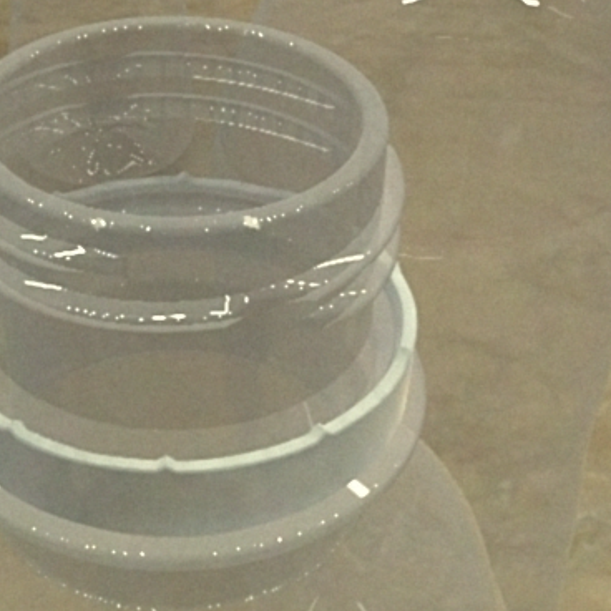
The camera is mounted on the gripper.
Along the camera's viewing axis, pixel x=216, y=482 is 83 millimetres out.
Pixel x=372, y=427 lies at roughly 88 millimetres from the camera.
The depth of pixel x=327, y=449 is 85 millimetres.
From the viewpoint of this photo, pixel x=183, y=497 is 83 millimetres away.
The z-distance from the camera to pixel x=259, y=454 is 83 millimetres.
